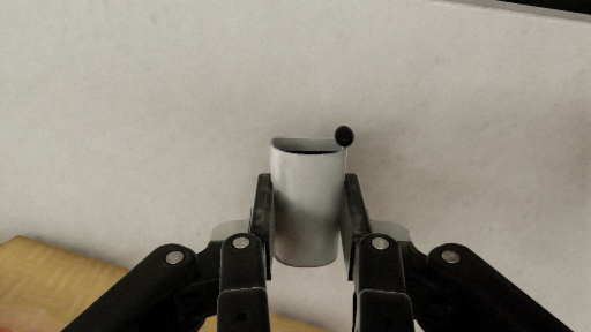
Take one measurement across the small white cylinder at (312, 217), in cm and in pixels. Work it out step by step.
Actual size ≈ 5.2 cm
Endpoints: (312, 137), (312, 267)
Size in pixels = 267 - 137 = 130 px
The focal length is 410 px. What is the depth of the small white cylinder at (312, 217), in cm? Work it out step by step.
Distance = focal length × actual size / size in pixels = 410 × 5.2 / 130 = 16.4 cm
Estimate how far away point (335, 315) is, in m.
0.251
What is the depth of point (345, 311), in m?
0.249
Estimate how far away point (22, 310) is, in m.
0.175
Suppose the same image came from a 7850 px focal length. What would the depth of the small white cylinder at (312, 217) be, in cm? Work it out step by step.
Distance = focal length × actual size / size in pixels = 7850 × 5.2 / 130 = 314.0 cm
